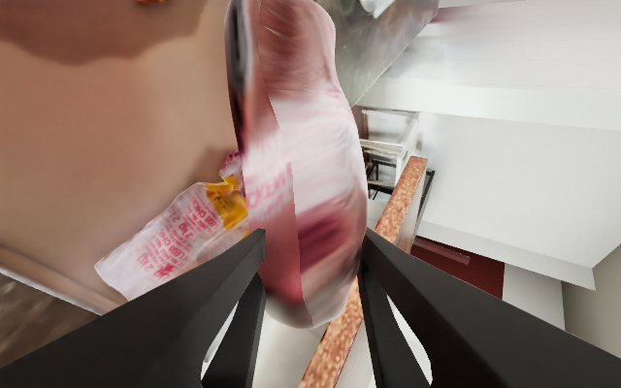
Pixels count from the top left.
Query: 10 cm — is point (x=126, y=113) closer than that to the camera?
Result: no
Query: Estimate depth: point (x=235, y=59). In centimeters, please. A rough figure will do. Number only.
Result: 8
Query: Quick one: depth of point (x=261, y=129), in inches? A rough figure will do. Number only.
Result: 4
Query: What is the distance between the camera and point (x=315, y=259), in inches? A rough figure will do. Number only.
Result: 3
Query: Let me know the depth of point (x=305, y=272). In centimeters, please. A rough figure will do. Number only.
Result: 8
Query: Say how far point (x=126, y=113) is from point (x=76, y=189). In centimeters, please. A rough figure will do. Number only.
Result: 9
